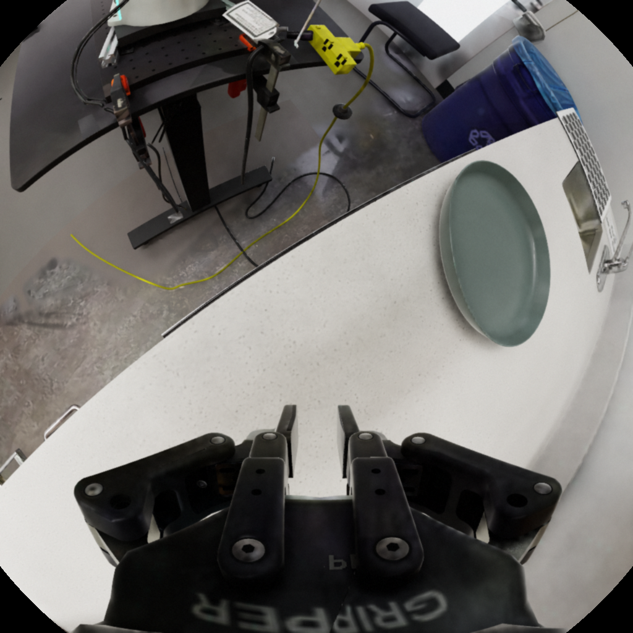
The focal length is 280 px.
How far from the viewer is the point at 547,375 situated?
15.66 inches

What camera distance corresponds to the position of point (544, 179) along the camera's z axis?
15.55 inches

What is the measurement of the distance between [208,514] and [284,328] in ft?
0.59

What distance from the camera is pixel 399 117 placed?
1275mm

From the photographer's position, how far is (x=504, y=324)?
32.7cm

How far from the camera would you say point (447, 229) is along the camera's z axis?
10.20 inches

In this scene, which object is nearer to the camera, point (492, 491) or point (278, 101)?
point (492, 491)

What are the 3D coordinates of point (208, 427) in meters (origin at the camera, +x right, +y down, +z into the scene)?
(-0.098, 0.100, 0.225)

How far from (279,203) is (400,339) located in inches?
38.79

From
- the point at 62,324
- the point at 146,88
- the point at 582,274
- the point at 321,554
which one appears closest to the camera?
the point at 321,554

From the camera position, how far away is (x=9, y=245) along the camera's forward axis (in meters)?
0.69

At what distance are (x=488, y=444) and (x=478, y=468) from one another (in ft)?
1.28

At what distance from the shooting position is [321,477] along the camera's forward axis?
0.26 metres

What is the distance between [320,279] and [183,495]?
0.692 ft

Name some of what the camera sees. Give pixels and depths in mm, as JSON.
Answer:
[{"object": "green plate", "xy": [484, 266], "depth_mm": 311}, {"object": "black chair", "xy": [402, 15], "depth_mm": 764}]

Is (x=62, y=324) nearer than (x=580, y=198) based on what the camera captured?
No

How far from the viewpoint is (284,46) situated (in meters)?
0.29

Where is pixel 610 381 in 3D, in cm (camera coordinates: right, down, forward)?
(73.5, 16.1, 39.9)
